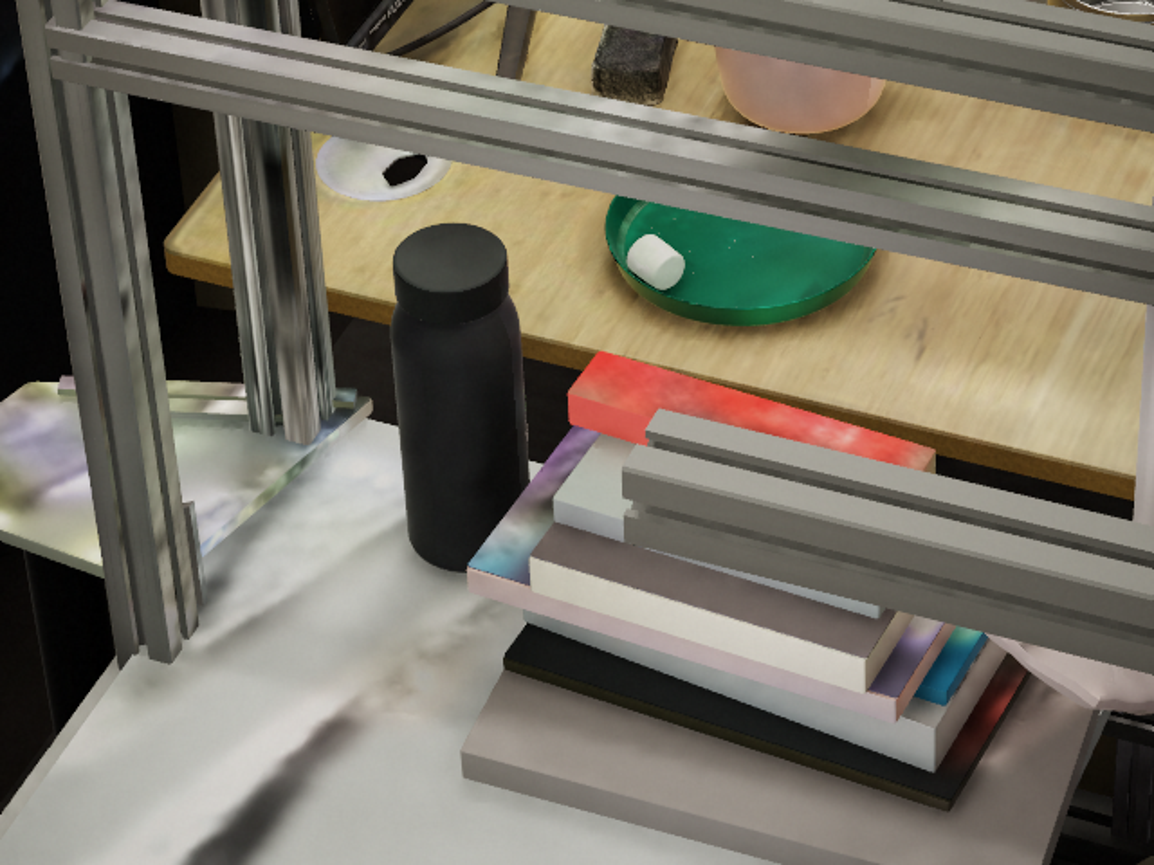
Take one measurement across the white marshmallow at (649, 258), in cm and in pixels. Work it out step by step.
Physical size ~ 3.7 cm
Edge pixels: (632, 245), (678, 279)
Apparent size = sqrt((678 - 632)**2 + (279 - 245)**2) = 57 px
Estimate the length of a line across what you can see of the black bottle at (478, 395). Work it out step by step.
Physical size ~ 7.9 cm
Edge pixels: (396, 401), (524, 392)
Apparent size = sqrt((524 - 396)**2 + (401 - 392)**2) = 128 px
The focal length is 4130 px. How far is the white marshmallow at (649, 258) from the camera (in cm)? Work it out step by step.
Distance from the camera = focal length * physical size / apparent size = 4130 * 3.7 / 57 = 268.1 cm
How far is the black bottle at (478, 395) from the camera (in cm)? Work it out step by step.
Distance from the camera = focal length * physical size / apparent size = 4130 * 7.9 / 128 = 254.9 cm
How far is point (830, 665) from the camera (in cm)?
236.9
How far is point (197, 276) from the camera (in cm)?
280.7
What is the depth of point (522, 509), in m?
2.51
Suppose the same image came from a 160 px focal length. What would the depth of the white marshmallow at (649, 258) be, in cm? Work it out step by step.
Distance from the camera = focal length * physical size / apparent size = 160 * 3.7 / 57 = 10.4 cm
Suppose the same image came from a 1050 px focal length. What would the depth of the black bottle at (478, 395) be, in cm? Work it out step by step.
Distance from the camera = focal length * physical size / apparent size = 1050 * 7.9 / 128 = 64.8 cm
